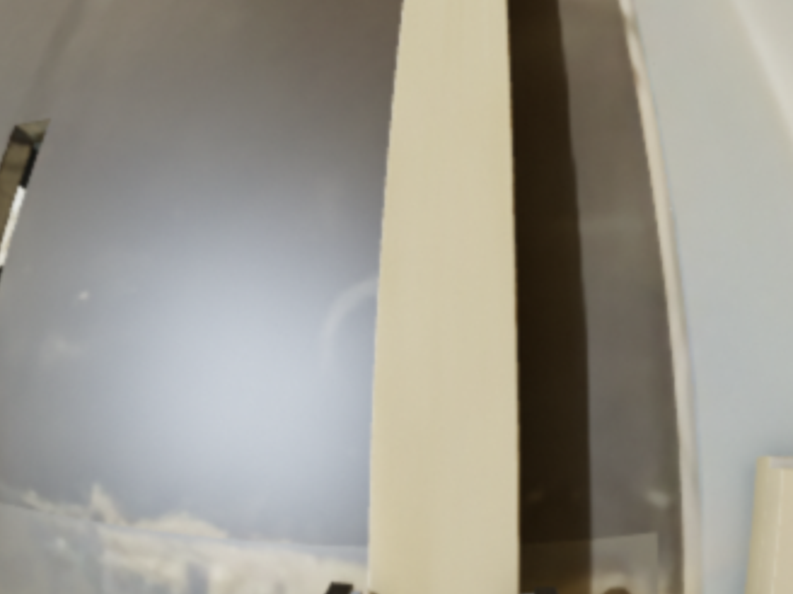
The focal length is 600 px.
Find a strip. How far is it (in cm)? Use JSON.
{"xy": [433, 486], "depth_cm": 12.6}
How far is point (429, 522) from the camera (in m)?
0.123
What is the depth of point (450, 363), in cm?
13.6
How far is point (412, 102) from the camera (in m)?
0.163
